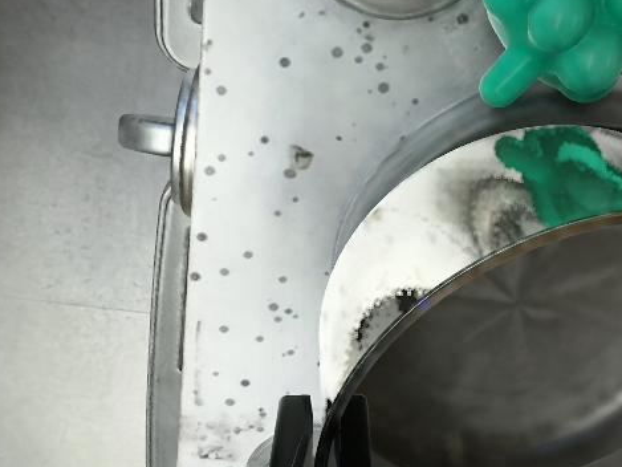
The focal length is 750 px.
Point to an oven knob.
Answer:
(137,132)

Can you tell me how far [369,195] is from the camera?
0.216 metres

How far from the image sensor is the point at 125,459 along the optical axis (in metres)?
1.072

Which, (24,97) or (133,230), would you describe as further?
(133,230)

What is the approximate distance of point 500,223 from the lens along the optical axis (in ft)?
0.477

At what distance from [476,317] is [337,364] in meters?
0.069

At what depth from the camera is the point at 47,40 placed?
77.2 centimetres

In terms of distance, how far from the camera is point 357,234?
18.9 cm

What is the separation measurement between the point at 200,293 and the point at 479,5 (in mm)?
121

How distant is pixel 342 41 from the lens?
201 mm

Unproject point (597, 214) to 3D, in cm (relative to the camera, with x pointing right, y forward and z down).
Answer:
(5.2, 13.3, -0.3)

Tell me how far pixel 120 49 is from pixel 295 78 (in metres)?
0.619

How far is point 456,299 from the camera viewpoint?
215 millimetres

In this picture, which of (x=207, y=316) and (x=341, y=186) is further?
(x=207, y=316)

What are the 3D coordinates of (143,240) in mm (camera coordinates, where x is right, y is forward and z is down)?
(-196, 891, 9)

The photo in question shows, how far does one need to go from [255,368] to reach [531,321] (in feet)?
0.309

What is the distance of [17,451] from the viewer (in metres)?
1.062

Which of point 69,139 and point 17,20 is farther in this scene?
point 69,139
